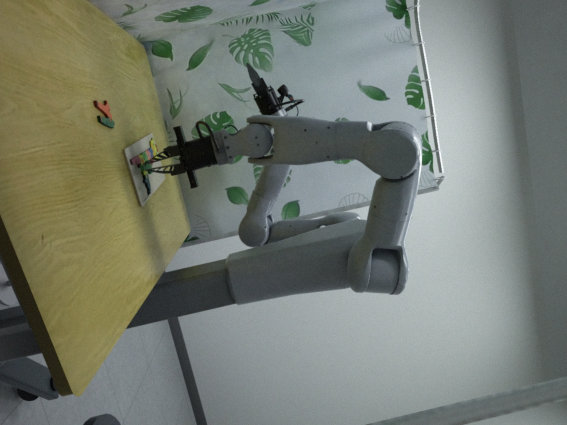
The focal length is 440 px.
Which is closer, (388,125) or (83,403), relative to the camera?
(388,125)

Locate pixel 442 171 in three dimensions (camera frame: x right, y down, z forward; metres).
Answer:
(0.574, -0.150, 1.586)

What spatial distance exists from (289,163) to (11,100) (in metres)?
0.54

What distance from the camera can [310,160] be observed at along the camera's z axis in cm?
93.2

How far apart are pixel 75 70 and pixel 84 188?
23.3 cm

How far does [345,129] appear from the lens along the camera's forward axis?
892 mm

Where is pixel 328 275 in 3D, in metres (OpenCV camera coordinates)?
(0.112, 0.158, 1.108)

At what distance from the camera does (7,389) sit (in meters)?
1.53

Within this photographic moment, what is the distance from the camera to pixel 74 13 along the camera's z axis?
0.85 metres

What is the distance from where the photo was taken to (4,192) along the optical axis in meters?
0.49

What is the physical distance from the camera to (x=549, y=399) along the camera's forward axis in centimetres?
46.7

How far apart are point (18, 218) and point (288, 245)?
743mm

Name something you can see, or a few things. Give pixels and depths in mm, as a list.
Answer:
- giraffe puzzle board [134, 148]: 1031 mm

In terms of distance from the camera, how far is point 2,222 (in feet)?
1.57

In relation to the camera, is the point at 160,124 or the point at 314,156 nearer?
the point at 314,156

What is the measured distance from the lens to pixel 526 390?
47.2cm

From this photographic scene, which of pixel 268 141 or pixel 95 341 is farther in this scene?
pixel 268 141

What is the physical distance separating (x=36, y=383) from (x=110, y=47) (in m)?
1.13
